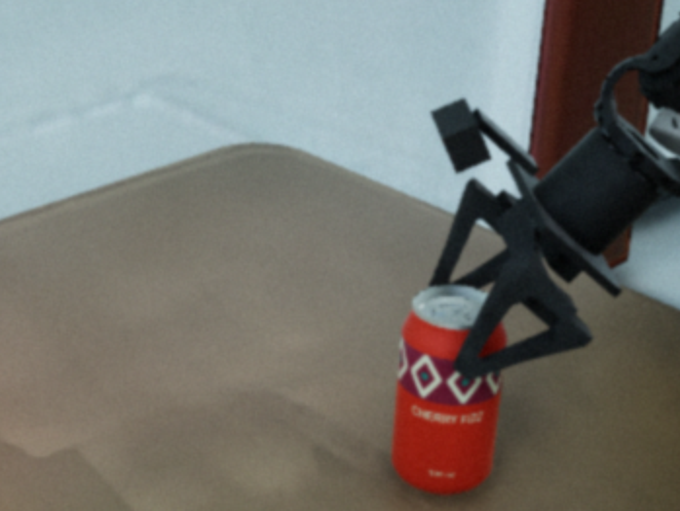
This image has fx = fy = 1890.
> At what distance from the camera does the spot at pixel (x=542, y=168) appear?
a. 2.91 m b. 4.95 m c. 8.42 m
a
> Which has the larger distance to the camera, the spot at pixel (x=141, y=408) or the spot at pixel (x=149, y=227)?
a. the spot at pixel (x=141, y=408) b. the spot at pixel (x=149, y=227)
b
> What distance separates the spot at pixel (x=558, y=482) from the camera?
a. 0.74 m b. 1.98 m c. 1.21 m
c
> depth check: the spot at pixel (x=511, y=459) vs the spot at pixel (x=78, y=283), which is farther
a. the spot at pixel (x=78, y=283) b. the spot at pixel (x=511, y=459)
a
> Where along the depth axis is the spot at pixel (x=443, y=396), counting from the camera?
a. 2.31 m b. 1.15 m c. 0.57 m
b
